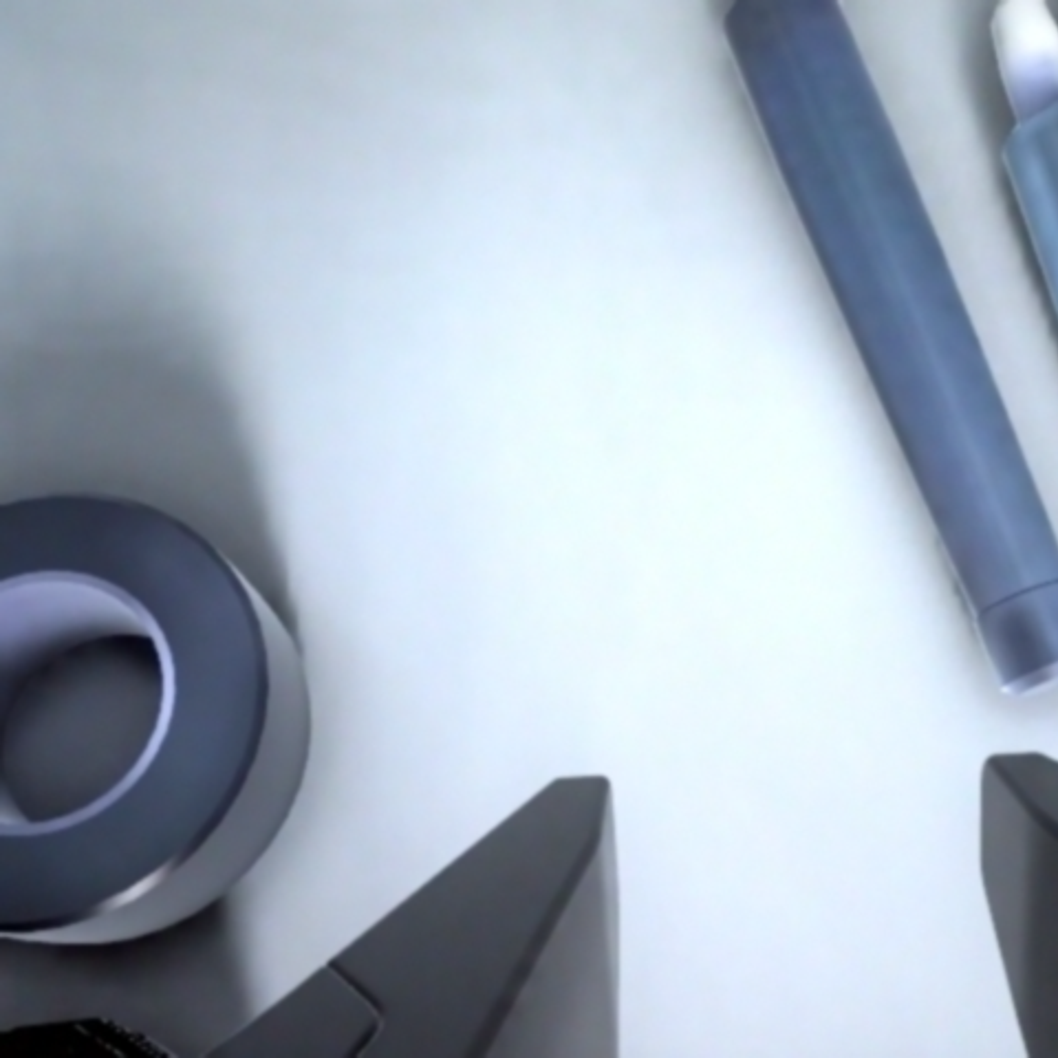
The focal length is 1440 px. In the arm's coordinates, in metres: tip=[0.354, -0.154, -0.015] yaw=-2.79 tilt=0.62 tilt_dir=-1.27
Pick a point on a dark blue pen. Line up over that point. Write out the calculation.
Dark blue pen: at (880, 245)
Spot straight below the gripper: (741, 904)
Offset right in the picture ≈ 0.022 m
Offset up in the picture ≈ 0.080 m
Picture right, in the arm's axes = (cos(yaw), sin(yaw)) = (cos(-2.79), sin(-2.79)) = (-0.939, -0.344)
Picture up, in the arm's axes = (-sin(yaw), cos(yaw)) = (0.344, -0.939)
Move = offset right × picture right + offset up × picture up = 0.022 × (-0.939, -0.344) + 0.080 × (0.344, -0.939) = (0.007, -0.083) m
New position = tip + move = (0.354, -0.154) + (0.007, -0.083) = (0.361, -0.237) m
Distance to move = √(0.007² + (-0.083)²) = 0.083 m
Lined up before the move (within 0.02 m)? 0.083 ≥ 0.02, so no
